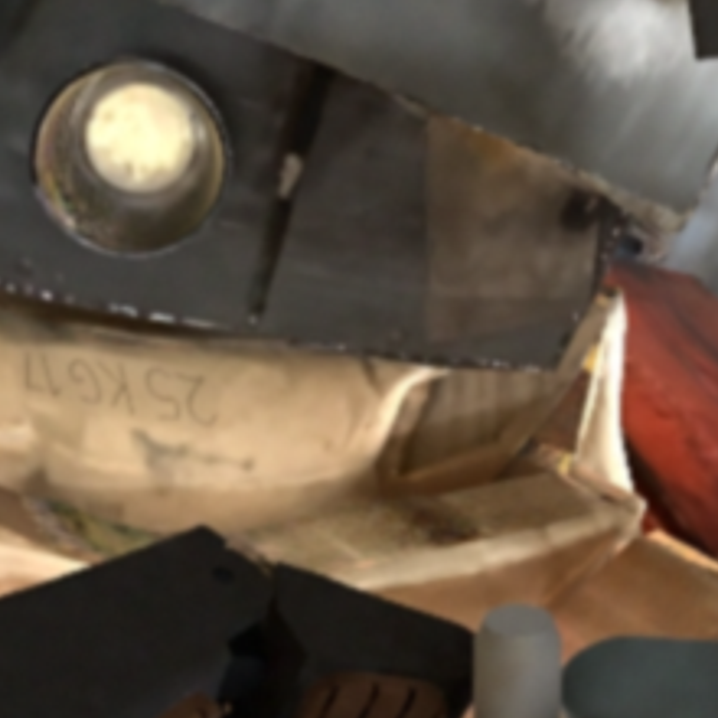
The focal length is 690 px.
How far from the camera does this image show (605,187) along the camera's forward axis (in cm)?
31.9

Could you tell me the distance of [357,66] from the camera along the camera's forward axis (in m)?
0.251

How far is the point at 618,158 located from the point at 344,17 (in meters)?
0.149

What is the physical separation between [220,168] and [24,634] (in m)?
0.305

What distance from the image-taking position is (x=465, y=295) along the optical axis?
0.447 metres

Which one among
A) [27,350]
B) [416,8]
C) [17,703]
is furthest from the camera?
[27,350]

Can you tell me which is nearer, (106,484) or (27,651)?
(27,651)

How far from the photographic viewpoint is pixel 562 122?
0.926 ft

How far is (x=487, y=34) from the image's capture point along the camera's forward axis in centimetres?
25.1

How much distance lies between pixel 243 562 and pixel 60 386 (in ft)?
1.211

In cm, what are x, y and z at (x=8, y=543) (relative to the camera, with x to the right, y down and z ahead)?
(-18.0, 10.2, 32.1)

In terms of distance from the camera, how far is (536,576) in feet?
1.537

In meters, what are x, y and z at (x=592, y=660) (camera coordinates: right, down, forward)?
(0.024, 0.035, 0.069)

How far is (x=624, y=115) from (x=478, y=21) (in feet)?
0.294

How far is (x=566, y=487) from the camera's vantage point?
54.9cm

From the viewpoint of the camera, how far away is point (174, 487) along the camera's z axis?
441mm

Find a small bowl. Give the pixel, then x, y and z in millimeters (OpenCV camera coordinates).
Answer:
(148,190), at (-118, -87, 360)

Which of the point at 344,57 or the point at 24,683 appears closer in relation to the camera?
the point at 24,683
